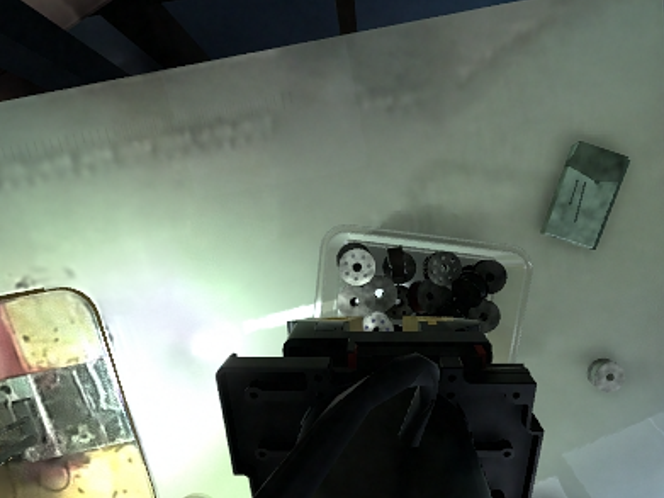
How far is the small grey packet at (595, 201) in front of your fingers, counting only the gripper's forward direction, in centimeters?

3.6 cm

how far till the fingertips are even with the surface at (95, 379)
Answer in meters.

0.014 m

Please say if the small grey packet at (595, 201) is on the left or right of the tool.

right

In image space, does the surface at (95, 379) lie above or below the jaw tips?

below

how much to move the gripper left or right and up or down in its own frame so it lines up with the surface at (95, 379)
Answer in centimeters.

left: 19.4 cm and down: 4.6 cm

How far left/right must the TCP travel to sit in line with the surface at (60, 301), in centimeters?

left: 21.1 cm

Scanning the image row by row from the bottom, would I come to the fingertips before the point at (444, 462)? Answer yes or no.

no

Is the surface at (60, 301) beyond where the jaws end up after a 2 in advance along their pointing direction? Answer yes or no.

no

